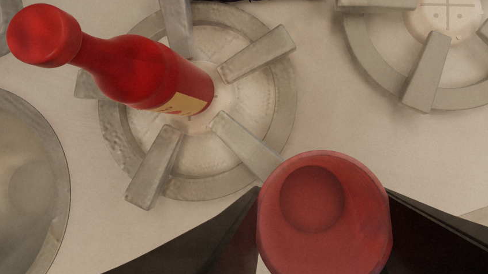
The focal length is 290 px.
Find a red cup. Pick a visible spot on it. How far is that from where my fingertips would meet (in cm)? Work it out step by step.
Where the fingertips would meet: at (313, 194), depth ≈ 10.6 cm
Red cup: at (295, 239), depth ≈ 12.1 cm
Forward = object depth - fingertip depth = 12.1 - 10.6 = 1.5 cm
Right of the fingertips ≈ -0.6 cm
Down from the fingertips ≈ 2.3 cm
Straight-line distance = √(forward² + right² + down²) = √(1.5² + (-0.6)² + 2.3²) = 2.8 cm
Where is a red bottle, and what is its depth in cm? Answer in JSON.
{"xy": [178, 89], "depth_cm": 13.0}
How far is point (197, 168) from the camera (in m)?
0.19
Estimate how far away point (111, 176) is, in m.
0.19
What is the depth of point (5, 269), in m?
0.22
